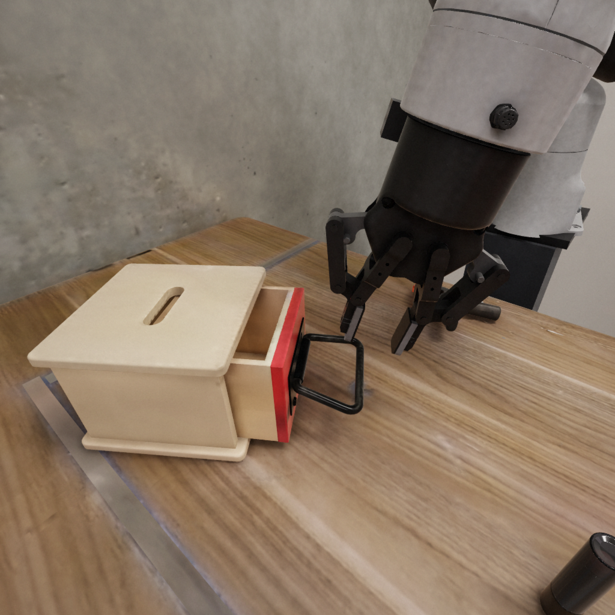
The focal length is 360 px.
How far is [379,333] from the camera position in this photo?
45.3cm

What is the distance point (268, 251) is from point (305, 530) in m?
0.477

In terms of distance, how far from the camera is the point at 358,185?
43.36 inches

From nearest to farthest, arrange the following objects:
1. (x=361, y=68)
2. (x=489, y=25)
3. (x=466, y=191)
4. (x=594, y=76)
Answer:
(x=489, y=25)
(x=466, y=191)
(x=594, y=76)
(x=361, y=68)

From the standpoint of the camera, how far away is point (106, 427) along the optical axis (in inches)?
12.40

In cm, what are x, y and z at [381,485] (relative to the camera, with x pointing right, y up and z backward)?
(6.0, -14.3, -29.2)

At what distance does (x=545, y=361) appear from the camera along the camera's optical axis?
403 mm

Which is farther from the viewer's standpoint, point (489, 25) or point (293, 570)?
point (293, 570)

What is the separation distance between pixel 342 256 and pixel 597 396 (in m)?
0.307

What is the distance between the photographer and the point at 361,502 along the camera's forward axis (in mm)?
281

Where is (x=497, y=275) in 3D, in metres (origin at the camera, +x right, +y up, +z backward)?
(0.133, 0.022, -0.254)

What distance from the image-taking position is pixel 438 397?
365mm

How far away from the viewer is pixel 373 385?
38.1 centimetres

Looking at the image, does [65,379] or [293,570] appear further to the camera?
[65,379]

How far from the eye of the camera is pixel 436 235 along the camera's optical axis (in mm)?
245

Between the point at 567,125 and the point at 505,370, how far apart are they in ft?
1.419

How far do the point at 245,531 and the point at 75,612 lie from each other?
0.111 m
